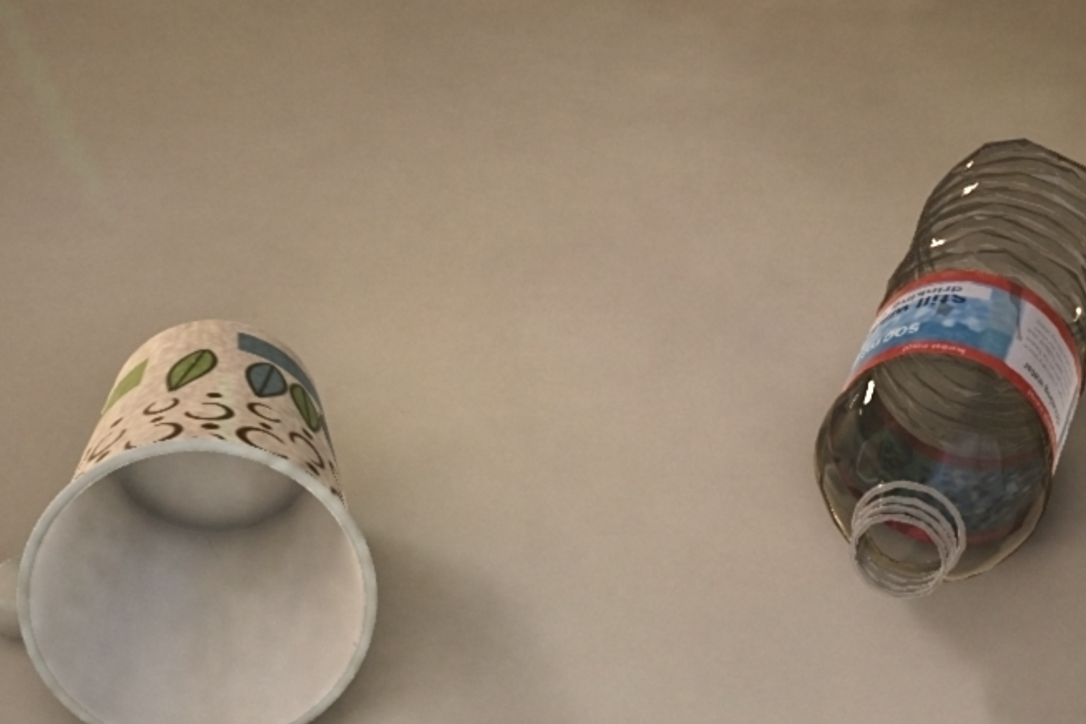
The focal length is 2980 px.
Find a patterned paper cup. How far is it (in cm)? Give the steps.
Position in the image: (243, 586)
Endpoints: (75, 472), (370, 635)
Apparent size = √((370 − 75)² + (635 − 472)²) = 337 px
Actual size ≈ 8.4 cm
Depth = focal length × actual size / apparent size = 2980 × 8.4 / 337 = 74.3 cm
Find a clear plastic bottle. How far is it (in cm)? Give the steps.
Position in the image: (952, 365)
Endpoints: (871, 327), (1070, 421)
Apparent size = √((1070 − 871)² + (421 − 327)²) = 220 px
Actual size ≈ 6.1 cm
Depth = focal length × actual size / apparent size = 2980 × 6.1 / 220 = 82.6 cm
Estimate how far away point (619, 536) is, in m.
0.84
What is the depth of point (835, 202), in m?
1.02
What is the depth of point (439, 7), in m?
1.16
